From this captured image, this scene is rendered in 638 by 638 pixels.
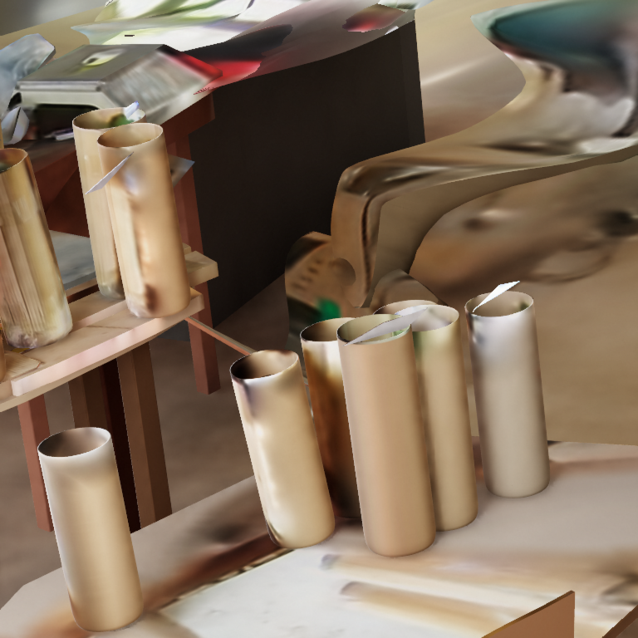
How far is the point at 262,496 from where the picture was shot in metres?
3.347

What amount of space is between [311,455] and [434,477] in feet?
0.671

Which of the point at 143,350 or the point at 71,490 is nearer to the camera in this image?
the point at 71,490

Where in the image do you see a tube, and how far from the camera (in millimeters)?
[517, 351], 3344 millimeters

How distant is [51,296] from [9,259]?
0.340 ft

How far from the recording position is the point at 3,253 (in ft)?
11.017

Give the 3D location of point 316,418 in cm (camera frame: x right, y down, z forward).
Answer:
(-0.5, 16.8, 340.4)

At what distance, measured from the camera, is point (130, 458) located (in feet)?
13.021

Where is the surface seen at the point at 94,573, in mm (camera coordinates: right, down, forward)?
(-347, 393, 3111)

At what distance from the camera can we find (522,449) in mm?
3408

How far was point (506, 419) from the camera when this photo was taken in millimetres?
3387

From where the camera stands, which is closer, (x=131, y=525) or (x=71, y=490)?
(x=71, y=490)

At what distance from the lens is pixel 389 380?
124.98 inches

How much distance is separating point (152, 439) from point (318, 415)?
1.285ft

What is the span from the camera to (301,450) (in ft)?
10.798

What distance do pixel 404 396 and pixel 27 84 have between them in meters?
1.635

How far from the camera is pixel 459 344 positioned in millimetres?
3270
